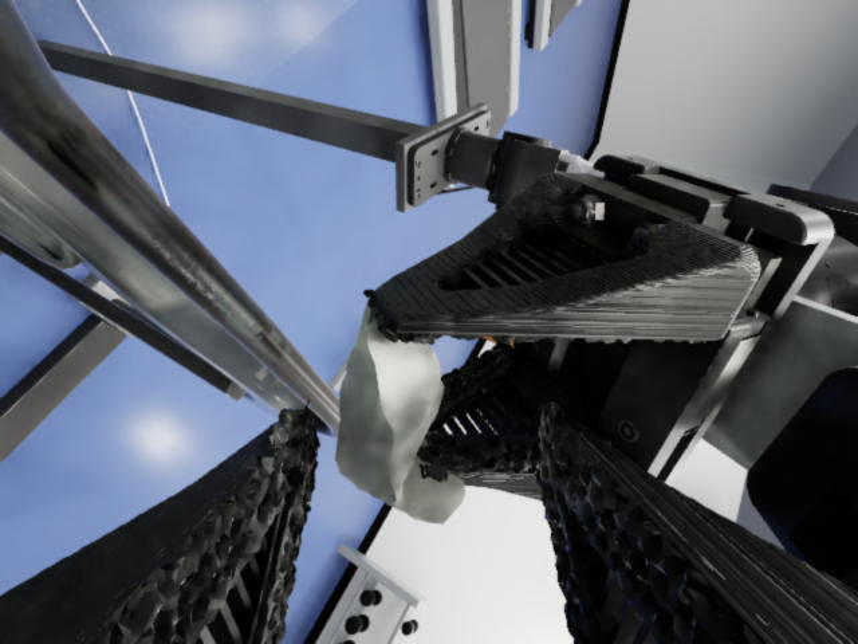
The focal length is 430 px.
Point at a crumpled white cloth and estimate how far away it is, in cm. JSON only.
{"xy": [380, 448], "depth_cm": 8.9}
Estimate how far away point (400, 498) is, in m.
0.097
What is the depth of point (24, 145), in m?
0.226
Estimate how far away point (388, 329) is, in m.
0.087
